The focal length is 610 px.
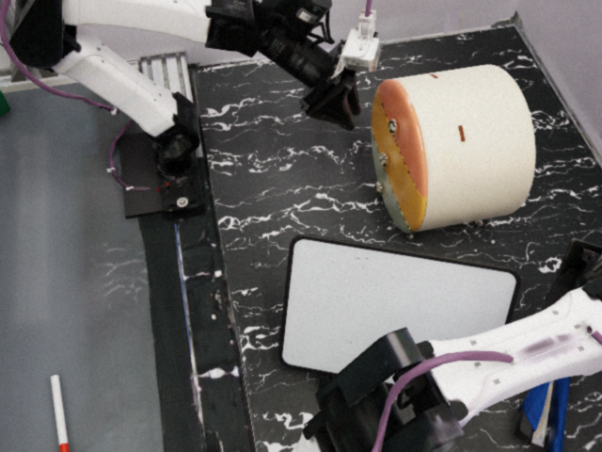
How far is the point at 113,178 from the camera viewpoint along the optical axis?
107.5cm

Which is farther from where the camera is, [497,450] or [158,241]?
[158,241]

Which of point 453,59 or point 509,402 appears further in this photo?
point 453,59

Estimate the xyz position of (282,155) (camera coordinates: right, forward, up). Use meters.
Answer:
(-0.034, 1.106, 0.128)

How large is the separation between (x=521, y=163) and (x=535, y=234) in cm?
22.3

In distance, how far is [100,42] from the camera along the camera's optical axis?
846mm

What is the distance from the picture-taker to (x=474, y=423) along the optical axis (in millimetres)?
860

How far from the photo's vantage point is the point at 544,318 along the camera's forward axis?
0.502 meters

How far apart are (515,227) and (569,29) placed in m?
0.426

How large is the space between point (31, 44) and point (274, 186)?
0.454 metres

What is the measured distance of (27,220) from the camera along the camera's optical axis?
102.5 centimetres

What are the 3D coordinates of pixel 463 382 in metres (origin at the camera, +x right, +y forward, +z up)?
(0.122, 0.455, -0.118)

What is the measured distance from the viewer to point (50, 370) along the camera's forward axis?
0.890 meters

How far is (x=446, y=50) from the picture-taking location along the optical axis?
4.133 ft

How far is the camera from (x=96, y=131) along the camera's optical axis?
1.131 metres

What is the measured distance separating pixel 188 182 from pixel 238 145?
4.91 inches

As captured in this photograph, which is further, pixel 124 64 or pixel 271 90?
pixel 271 90
